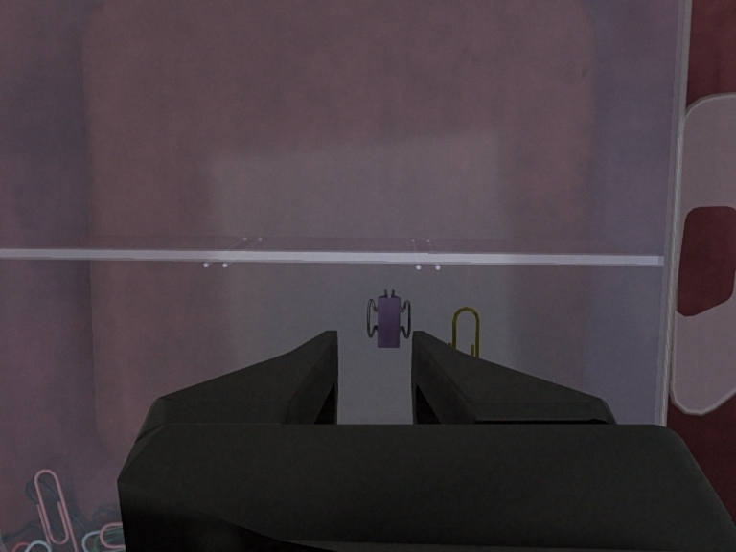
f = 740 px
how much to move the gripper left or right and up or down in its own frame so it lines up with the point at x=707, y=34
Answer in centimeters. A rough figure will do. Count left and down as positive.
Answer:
-9, -7
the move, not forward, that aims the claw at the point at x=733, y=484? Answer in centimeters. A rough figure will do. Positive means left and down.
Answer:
-10, 5
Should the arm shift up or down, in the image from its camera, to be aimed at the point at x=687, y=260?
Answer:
up
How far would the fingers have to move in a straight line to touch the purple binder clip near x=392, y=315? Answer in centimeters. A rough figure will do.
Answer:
2
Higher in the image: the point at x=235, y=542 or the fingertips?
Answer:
the fingertips
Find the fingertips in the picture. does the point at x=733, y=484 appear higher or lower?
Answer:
lower
